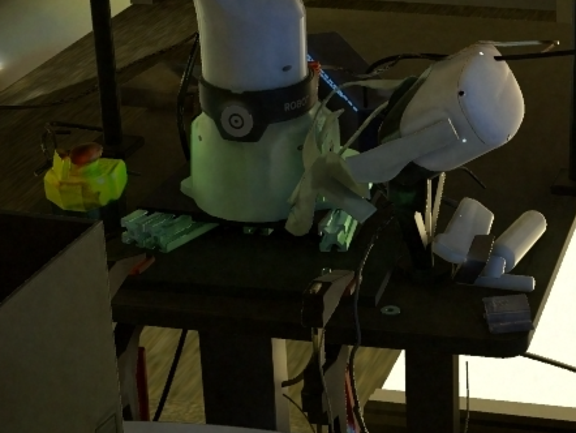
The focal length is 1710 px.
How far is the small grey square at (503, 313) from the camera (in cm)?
171.0
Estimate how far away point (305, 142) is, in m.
1.747
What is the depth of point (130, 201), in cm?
195.7
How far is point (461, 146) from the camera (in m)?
1.644
